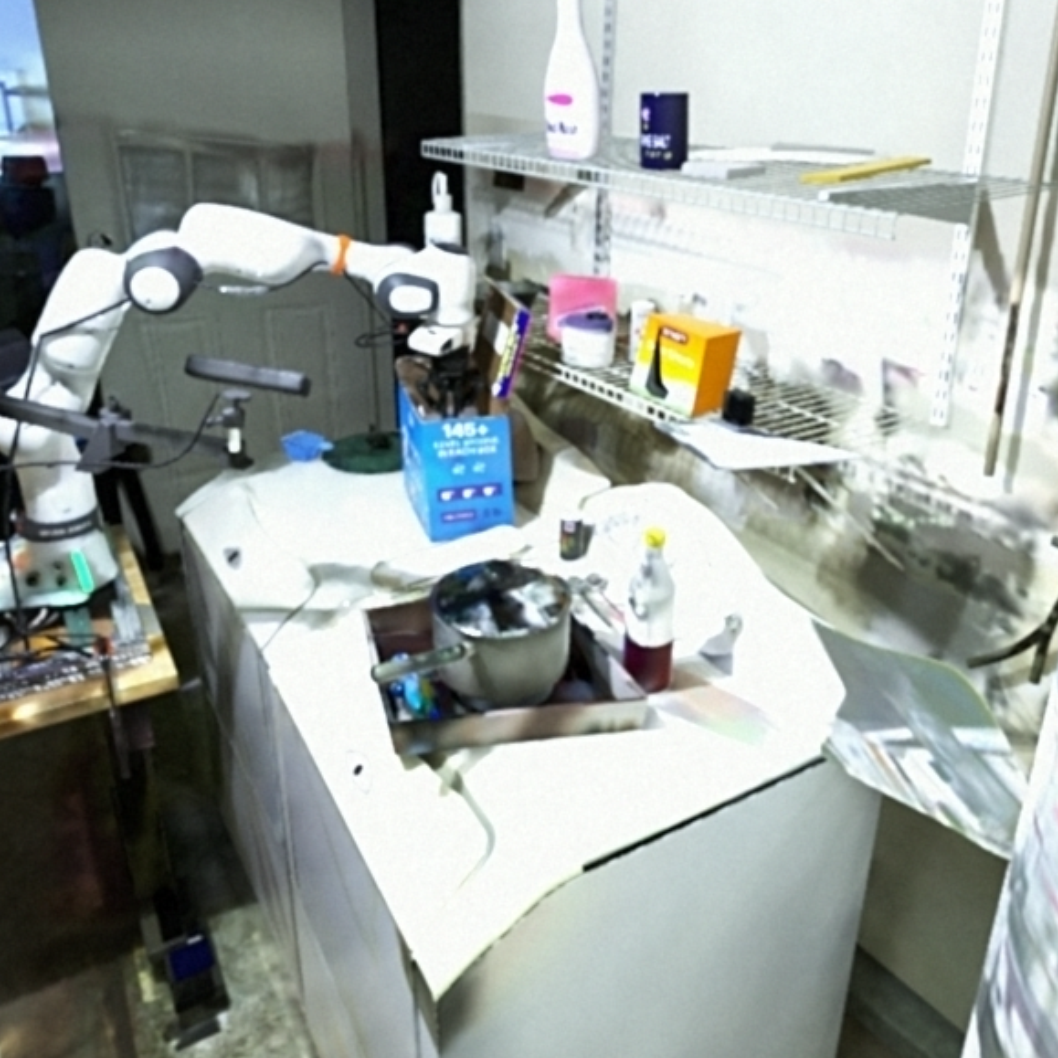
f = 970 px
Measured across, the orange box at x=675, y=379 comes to 0.6 ft.
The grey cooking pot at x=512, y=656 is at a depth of 4.2 ft.
